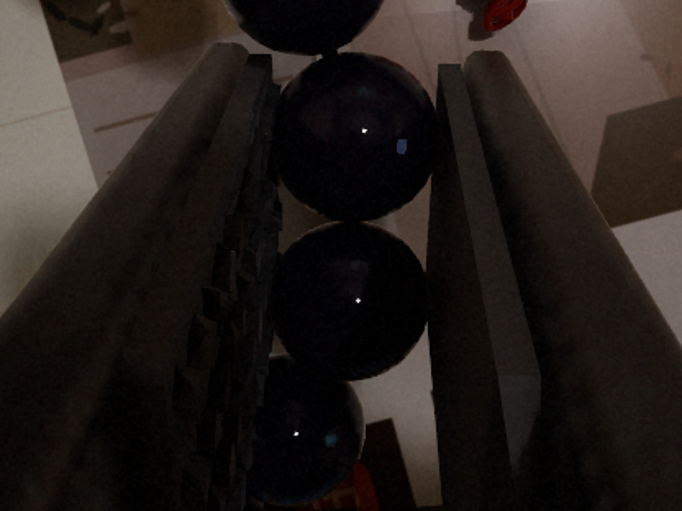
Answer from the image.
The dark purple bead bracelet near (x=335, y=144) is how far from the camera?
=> about 72 millimeters
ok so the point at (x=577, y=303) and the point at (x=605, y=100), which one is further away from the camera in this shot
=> the point at (x=605, y=100)
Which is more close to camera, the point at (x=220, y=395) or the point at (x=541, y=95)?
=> the point at (x=220, y=395)
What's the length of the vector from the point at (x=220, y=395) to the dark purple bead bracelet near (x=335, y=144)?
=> about 25 millimeters
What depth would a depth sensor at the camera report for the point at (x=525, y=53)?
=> about 132 millimeters
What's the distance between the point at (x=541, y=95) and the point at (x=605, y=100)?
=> about 9 millimeters
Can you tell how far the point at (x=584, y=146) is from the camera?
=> about 134 millimeters
